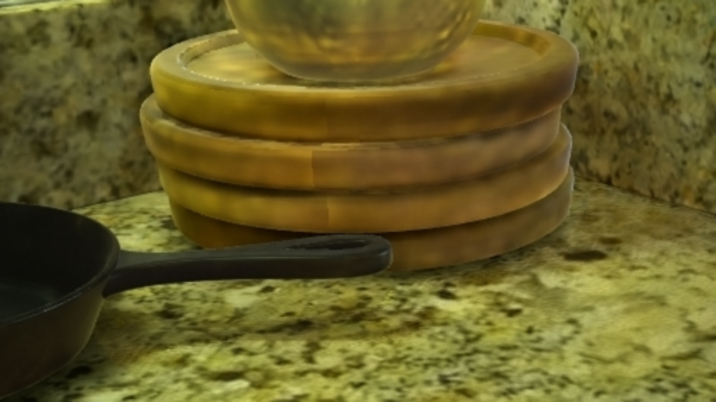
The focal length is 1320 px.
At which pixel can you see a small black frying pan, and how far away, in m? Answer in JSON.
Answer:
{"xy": [60, 263], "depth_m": 0.523}

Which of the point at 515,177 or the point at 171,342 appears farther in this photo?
the point at 515,177

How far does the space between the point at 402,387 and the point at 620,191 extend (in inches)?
9.60

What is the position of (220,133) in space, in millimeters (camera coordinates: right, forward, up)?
(-56, 535, 27)

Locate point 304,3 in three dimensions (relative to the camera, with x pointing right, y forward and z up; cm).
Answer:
(-2.1, 51.6, 7.7)

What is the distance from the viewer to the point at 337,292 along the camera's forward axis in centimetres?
52.6

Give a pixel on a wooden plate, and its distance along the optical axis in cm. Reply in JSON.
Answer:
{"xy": [193, 158], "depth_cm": 54.0}

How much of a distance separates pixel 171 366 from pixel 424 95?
142 mm

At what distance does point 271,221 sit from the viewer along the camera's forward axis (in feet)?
1.754

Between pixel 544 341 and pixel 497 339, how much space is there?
1.7 centimetres

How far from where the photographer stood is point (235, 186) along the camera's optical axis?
0.538m

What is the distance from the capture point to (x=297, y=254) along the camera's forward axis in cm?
47.5

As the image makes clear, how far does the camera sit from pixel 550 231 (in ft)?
1.907

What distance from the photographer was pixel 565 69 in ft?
1.819

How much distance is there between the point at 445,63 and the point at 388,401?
20.2 centimetres

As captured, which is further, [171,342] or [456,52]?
[456,52]

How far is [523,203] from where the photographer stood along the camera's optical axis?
1.814 ft

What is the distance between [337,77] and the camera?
0.542 m

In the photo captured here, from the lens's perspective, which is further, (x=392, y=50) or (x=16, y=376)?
(x=392, y=50)
